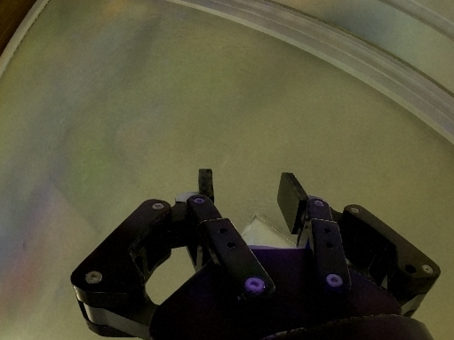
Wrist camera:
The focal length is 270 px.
> Compute the lateral displacement of pixel <420, 54> from the center of the fingertips.
A) right: 31.7 cm
B) left: 31.7 cm
A)
> If I wanted my jaws lined up with pixel <432, 78>, how far would I slide sideways?
A) left: 32.3 cm
B) right: 32.3 cm
B)
> Quick check: fingertips to pixel <432, 78>, along the approach axis, how far?
A) 10.5 cm
B) 17.5 cm
B)
> Need the left-right offset of pixel <275, 165> wrt the fingertips.
A) left: 7.8 cm
B) right: 7.8 cm
B)
> how far forward must the claw go to be level with pixel <420, 54>
A) 20.2 cm
B) 10.4 cm
A)
